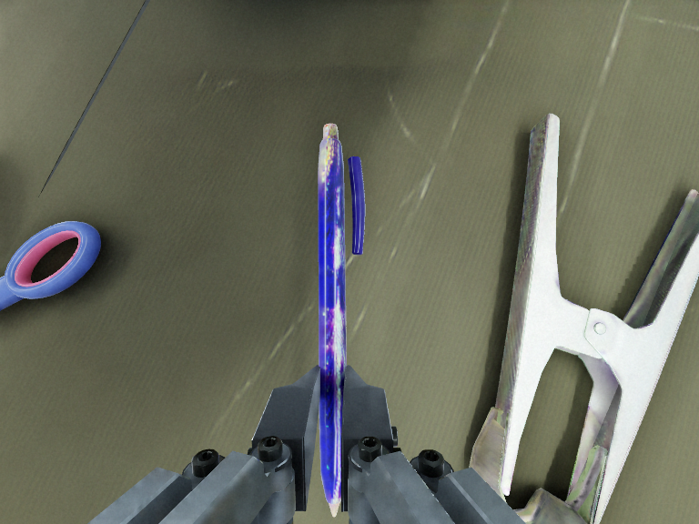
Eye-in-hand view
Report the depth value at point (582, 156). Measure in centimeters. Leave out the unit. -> 22.1
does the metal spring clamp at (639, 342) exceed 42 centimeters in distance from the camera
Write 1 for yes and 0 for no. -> 0
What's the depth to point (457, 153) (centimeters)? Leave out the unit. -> 22.0
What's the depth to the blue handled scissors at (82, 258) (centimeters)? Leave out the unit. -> 19.5
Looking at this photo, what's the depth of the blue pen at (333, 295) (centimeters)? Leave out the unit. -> 14.5
